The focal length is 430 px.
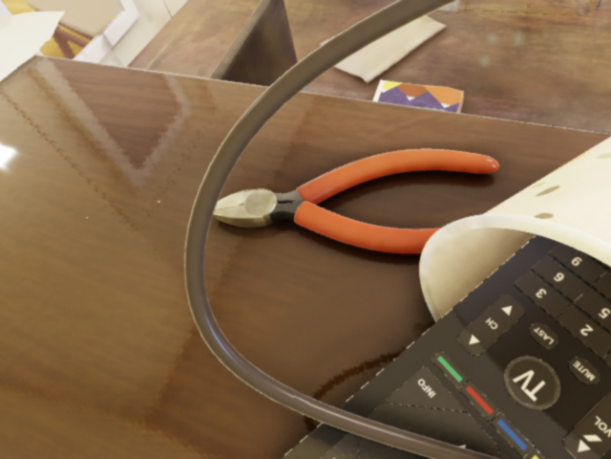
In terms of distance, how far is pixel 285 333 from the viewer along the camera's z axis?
0.16m

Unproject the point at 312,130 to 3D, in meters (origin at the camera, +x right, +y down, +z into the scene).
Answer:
(0.004, -0.050, 0.215)

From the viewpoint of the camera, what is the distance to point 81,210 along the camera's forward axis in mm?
214

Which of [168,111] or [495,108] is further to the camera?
[495,108]

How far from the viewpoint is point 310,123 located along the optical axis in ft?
0.71

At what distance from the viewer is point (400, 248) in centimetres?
16.4

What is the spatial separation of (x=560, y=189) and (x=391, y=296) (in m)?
0.08

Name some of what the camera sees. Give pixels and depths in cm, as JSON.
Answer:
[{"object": "cable", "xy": [194, 251], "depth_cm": 8.7}]

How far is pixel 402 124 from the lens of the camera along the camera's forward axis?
20.7cm

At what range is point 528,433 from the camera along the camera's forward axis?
105 millimetres

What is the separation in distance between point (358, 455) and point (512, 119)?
51.8cm

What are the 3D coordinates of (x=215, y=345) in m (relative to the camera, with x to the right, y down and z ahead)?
(-0.020, 0.026, 0.095)

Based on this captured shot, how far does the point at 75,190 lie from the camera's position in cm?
22.2

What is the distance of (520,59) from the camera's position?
1.910 ft

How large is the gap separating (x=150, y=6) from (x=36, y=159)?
1318mm

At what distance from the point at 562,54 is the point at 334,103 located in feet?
1.69

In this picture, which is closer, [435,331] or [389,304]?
[435,331]

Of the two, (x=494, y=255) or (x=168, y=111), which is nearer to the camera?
(x=494, y=255)
